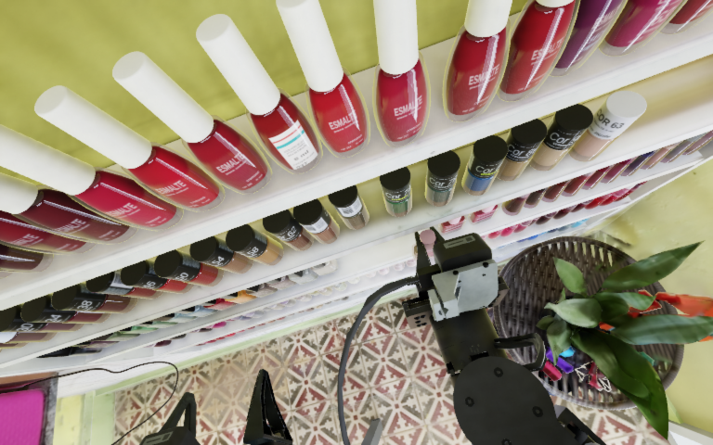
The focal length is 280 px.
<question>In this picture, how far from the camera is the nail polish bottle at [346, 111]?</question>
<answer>13.6 cm</answer>
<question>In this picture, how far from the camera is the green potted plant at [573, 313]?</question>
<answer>62.7 cm</answer>
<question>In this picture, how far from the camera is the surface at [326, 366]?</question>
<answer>146.3 cm</answer>
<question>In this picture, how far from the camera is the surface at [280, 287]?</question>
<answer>44.2 cm</answer>
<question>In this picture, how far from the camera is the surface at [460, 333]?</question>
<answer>26.2 cm</answer>
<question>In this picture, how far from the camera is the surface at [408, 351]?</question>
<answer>141.4 cm</answer>
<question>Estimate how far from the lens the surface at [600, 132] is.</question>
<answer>24.7 cm</answer>
